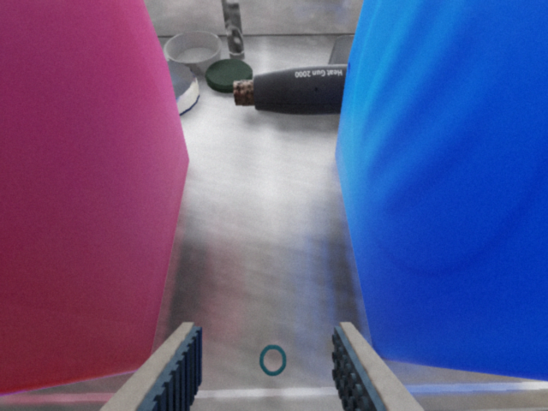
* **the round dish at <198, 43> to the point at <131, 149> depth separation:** 0.281 metres
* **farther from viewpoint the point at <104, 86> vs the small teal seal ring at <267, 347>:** the small teal seal ring at <267, 347>
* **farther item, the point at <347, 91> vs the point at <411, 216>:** the point at <347, 91>
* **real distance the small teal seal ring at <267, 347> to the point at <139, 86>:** 0.253 metres
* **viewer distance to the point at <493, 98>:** 0.102 metres
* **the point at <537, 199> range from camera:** 0.087 metres
